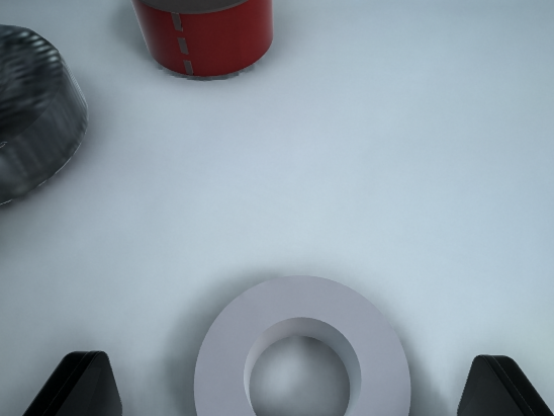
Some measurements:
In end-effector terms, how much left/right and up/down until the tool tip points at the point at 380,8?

right by 4.1 cm / up by 7.9 cm

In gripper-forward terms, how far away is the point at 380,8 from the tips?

13.6 cm

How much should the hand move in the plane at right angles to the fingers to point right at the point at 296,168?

right by 0.2 cm / up by 2.7 cm

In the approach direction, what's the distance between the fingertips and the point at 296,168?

5.9 cm

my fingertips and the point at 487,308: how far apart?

5.8 cm

